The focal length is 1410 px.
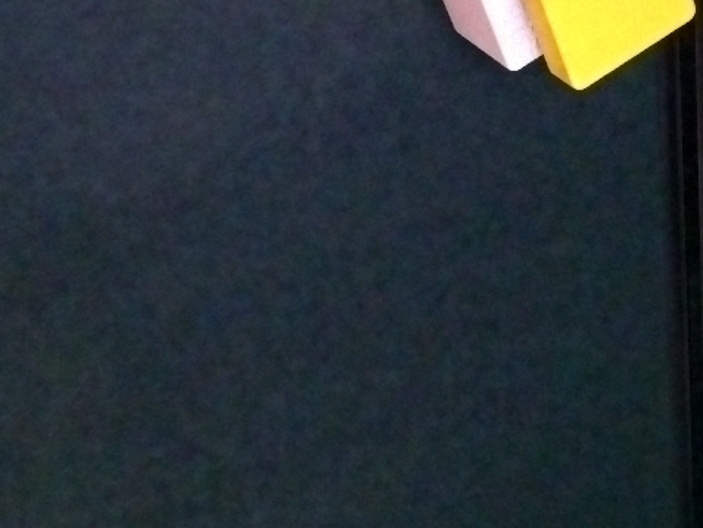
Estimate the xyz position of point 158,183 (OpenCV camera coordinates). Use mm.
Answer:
(-37, -15, 268)

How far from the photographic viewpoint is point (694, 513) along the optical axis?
380mm

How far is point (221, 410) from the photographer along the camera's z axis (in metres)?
0.30

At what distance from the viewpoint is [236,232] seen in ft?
0.92

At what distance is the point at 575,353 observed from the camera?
34.1 centimetres

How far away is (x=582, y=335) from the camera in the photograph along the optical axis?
339mm

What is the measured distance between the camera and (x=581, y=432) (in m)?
0.36

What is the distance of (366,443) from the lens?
0.33 m

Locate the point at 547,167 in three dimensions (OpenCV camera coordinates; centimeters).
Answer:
(4.1, -2.1, 30.8)

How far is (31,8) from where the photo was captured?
0.783ft

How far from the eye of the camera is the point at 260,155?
0.28 meters
